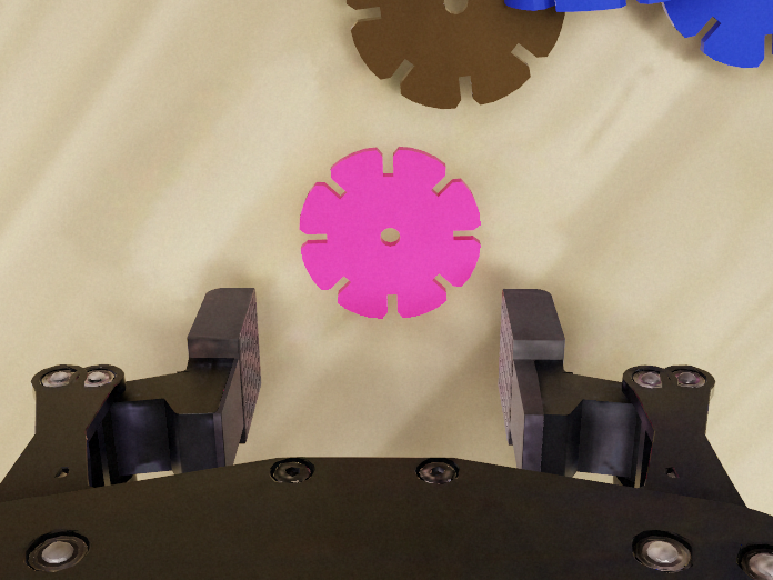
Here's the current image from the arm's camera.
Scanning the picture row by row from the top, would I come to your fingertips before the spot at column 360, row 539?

Yep

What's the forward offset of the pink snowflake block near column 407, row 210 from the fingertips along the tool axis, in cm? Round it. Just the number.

2

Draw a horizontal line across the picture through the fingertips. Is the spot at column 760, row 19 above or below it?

Above

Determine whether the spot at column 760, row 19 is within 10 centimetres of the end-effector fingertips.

Yep

